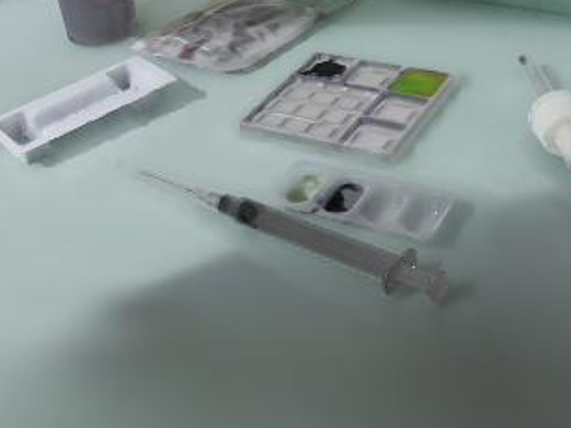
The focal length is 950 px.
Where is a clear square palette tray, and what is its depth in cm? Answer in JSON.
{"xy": [326, 114], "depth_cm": 41.5}
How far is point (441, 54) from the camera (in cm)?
45.5
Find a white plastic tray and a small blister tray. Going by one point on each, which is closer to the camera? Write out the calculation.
White plastic tray: at (106, 95), depth ≈ 44.2 cm
Small blister tray: at (304, 194), depth ≈ 35.9 cm
Comparison: 35.9 < 44.2
Answer: small blister tray
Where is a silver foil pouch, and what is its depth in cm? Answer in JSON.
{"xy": [283, 15], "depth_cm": 50.2}
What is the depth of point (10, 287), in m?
0.337
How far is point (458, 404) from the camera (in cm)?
26.9
